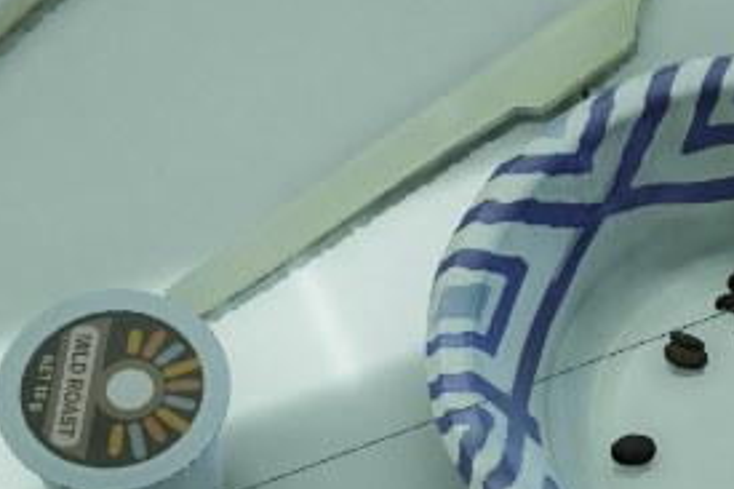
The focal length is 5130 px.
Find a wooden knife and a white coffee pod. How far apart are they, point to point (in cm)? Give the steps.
Wooden knife: pixel (342, 201), depth ≈ 118.8 cm
White coffee pod: pixel (84, 380), depth ≈ 111.5 cm
Offset across the image ≈ 6.7 cm
Depth offset = 118.8 - 111.5 = 7.3 cm
Total distance = √(offset across the image² + depth offset²) = √(6.7² + 7.3²) = 9.9 cm
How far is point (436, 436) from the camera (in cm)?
116.0
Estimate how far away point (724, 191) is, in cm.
117.3
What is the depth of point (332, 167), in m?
1.197
